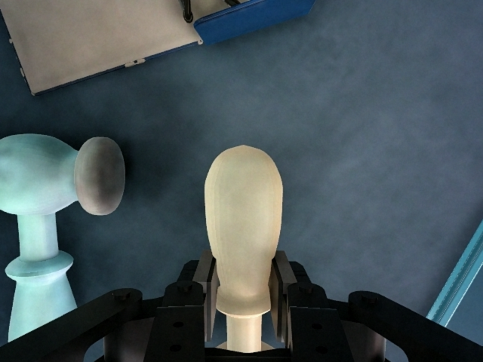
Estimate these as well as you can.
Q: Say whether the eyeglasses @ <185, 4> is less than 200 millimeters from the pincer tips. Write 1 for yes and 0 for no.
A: 1
